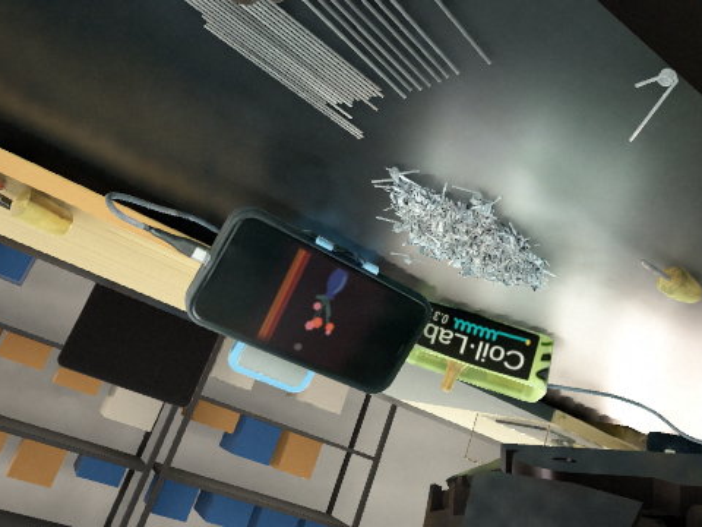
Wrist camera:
Camera distance of the black phone near (382, 319)? A rough figure will do. Tell me briefly.
Seen from the camera, the black phone near (382, 319) lies at a depth of 0.40 m.

Camera distance of pixel (556, 173)? A rough figure will do. Tell me briefly.
Seen from the camera, pixel (556, 173) lies at a depth of 0.22 m.

Camera distance of pixel (410, 306)? A rough figure will do. Tell me briefly.
Seen from the camera, pixel (410, 306) lies at a depth of 0.40 m.

Camera distance of pixel (218, 60)? A rough figure will do. Tell me briefly.
Seen from the camera, pixel (218, 60) lies at a depth of 0.24 m.

Camera distance of pixel (506, 172)? A rough figure will do. Tell me briefly.
Seen from the camera, pixel (506, 172) lies at a depth of 0.23 m.

Camera distance of pixel (287, 148)? A rough figure will do. Tell me briefly.
Seen from the camera, pixel (287, 148) lies at a depth of 0.29 m.

how much further is pixel (385, 297) than pixel (288, 142) from the cam
A rough figure will do. Tell me briefly.
The difference in camera distance, pixel (385, 297) minus pixel (288, 142), is 0.11 m.

